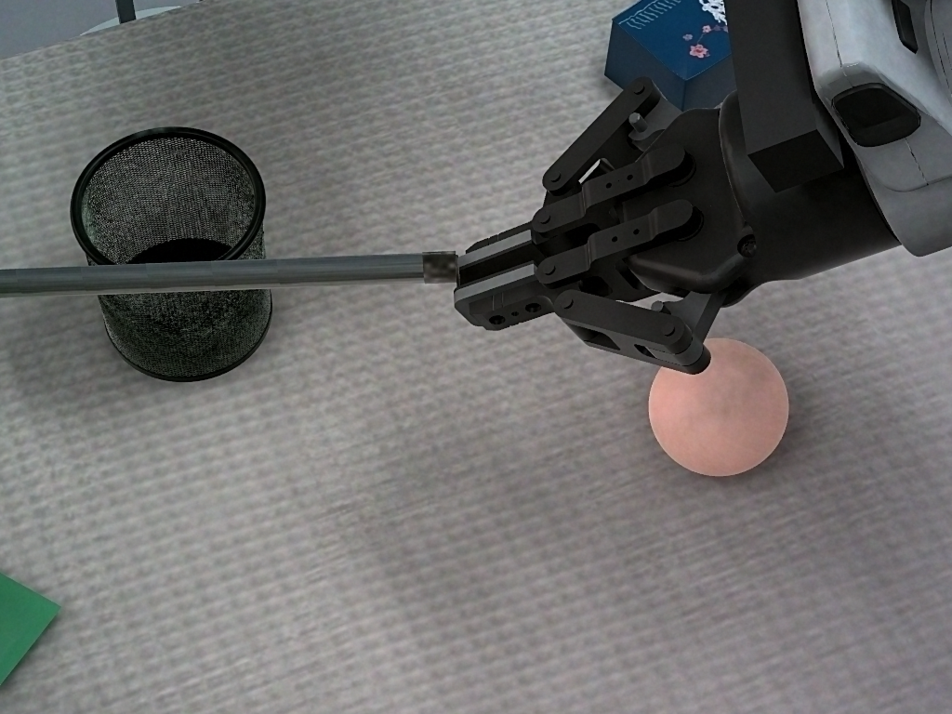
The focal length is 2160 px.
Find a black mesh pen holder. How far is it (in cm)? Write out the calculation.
Location: (248, 239)
Endpoints: (71, 198), (265, 190)
Apparent size = √((265 - 71)² + (198 - 190)²) = 194 px
Actual size ≈ 8.5 cm
Depth = focal length · actual size / apparent size = 2160 · 8.5 / 194 = 94.6 cm
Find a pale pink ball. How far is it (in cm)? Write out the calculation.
Location: (695, 417)
Endpoints: (661, 446), (779, 372)
Apparent size = √((779 - 661)² + (446 - 372)²) = 139 px
Actual size ≈ 6.1 cm
Depth = focal length · actual size / apparent size = 2160 · 6.1 / 139 = 94.8 cm
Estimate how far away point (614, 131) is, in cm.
84.5
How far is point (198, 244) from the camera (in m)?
1.047
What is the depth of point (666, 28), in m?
1.076
